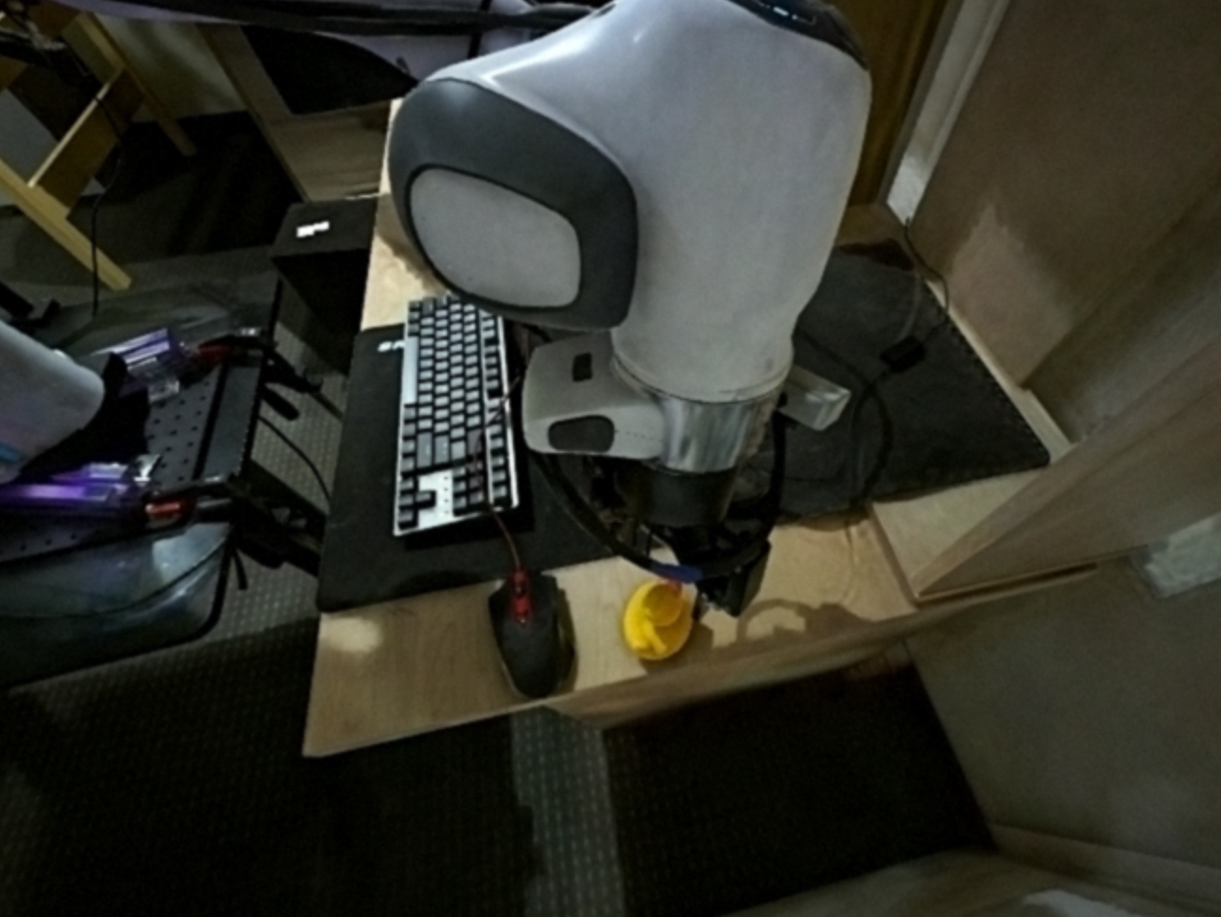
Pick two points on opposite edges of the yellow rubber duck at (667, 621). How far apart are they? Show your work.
Physical size ≈ 6.1 cm
Edges: (627, 610), (690, 628)
Size in pixels = √((690 - 627)² + (628 - 610)²) = 66 px
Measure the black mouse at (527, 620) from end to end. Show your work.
Physical size ≈ 12.1 cm
Edges: (516, 572), (546, 698)
Size in pixels = √((546 - 516)² + (698 - 572)²) = 130 px
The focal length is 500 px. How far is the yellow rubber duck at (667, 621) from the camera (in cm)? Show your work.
Distance = focal length · physical size / size in pixels = 500 · 6.1 / 66 = 46.2 cm
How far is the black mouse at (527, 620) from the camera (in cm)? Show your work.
Distance = focal length · physical size / size in pixels = 500 · 12.1 / 130 = 46.5 cm
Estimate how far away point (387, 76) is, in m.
0.764
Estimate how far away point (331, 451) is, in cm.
151.8
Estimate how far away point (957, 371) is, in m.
0.616
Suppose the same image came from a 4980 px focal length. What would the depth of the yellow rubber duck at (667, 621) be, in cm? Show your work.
Distance = focal length · physical size / size in pixels = 4980 · 6.1 / 66 = 460.3 cm
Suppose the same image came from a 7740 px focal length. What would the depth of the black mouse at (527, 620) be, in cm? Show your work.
Distance = focal length · physical size / size in pixels = 7740 · 12.1 / 130 = 720.4 cm
